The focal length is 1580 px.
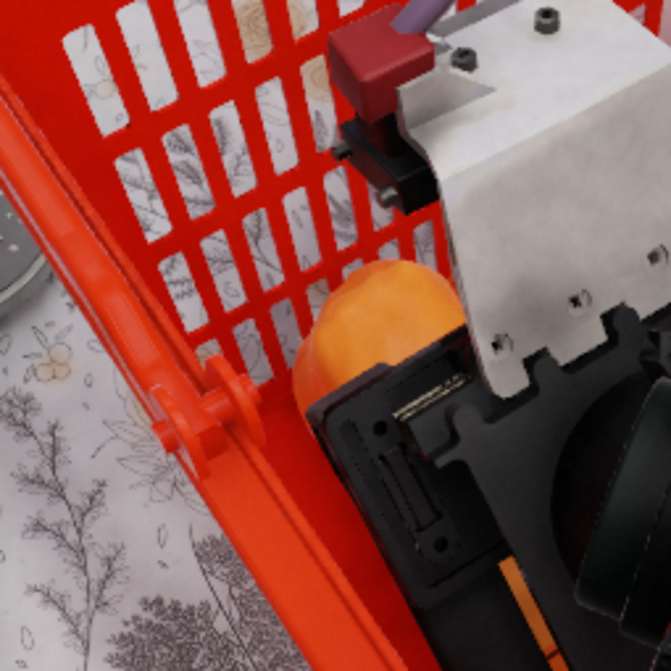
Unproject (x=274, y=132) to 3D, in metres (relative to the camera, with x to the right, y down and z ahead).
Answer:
(-0.025, -0.084, 0.661)

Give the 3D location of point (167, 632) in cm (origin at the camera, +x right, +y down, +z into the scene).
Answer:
(-5.9, 10.4, 54.9)

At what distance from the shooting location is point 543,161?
31.1 centimetres

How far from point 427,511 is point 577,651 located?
0.143ft

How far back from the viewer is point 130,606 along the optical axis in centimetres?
55.5

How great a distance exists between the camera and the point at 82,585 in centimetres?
56.0

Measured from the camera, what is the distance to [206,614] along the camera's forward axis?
1.811 ft

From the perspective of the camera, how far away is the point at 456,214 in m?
0.306

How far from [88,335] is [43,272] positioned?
1.18 inches

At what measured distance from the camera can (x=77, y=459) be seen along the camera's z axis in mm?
587

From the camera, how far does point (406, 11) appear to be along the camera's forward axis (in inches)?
11.84

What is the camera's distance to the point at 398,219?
0.548 meters

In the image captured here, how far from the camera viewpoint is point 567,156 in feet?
1.027

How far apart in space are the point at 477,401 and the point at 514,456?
1.4 centimetres

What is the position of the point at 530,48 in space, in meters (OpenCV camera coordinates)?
(0.039, -0.058, 0.321)
